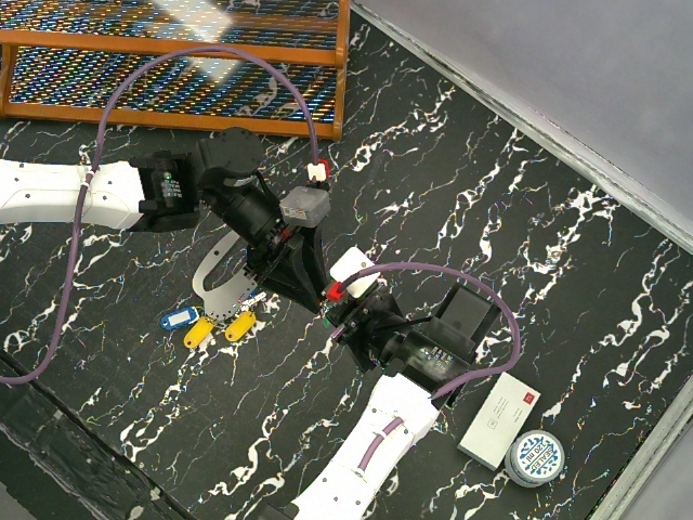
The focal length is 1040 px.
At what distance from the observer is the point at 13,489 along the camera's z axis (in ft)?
4.366

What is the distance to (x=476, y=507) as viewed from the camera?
132.9 cm

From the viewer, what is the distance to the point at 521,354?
1392 mm

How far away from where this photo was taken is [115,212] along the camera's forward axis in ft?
3.656

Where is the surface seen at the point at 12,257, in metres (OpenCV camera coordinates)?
(-0.460, -0.004, 1.427)

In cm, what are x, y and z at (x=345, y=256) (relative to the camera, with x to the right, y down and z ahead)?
(-0.1, -0.4, 106.9)

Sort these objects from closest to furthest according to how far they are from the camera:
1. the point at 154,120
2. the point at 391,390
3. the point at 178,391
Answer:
the point at 391,390 < the point at 178,391 < the point at 154,120

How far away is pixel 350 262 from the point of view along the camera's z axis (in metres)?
1.069

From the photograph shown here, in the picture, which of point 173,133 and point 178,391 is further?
point 173,133

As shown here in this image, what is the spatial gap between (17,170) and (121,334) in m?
0.396

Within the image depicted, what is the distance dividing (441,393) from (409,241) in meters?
0.504

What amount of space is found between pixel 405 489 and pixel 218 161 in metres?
0.508

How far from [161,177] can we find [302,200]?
0.165 meters

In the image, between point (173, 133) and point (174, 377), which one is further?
point (173, 133)

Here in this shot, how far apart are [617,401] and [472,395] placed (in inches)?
7.59

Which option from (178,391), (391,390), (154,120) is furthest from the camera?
(154,120)

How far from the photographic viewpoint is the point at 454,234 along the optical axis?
4.739 ft

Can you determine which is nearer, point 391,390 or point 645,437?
point 391,390

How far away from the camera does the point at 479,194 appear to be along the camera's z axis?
1464 mm

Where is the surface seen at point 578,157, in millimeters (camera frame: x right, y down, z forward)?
(337, -148, 1503)

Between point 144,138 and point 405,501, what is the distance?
0.626 m

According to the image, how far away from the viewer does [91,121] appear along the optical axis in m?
1.467

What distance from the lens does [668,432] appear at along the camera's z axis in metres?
1.375
